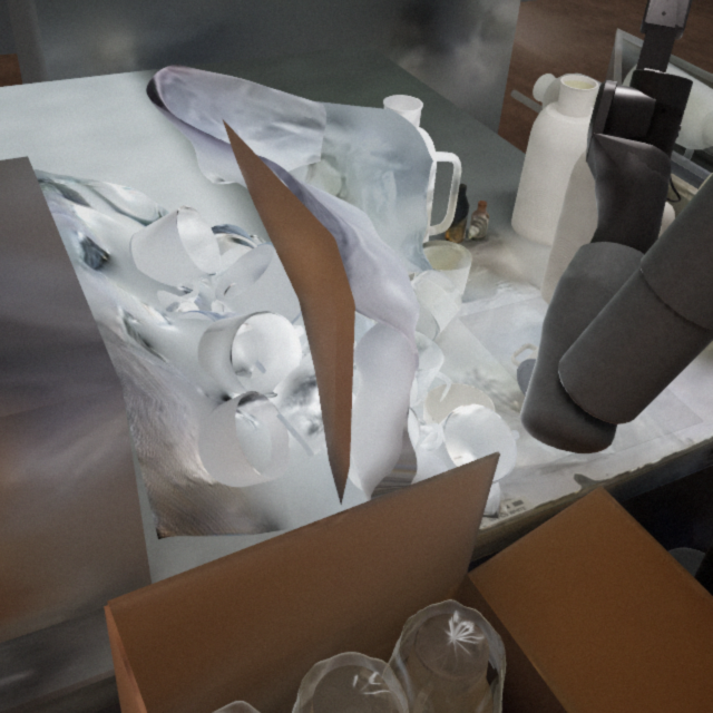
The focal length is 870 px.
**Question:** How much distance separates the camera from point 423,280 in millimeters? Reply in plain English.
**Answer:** Looking through the camera, point 423,280 is about 1280 mm away.

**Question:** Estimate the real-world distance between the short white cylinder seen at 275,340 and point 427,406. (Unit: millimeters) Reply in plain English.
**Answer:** The segment joining the short white cylinder seen at 275,340 and point 427,406 has a length of 266 mm.

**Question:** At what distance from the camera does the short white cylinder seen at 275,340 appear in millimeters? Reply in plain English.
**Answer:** The camera sees the short white cylinder seen at 275,340 at a depth of 950 mm.

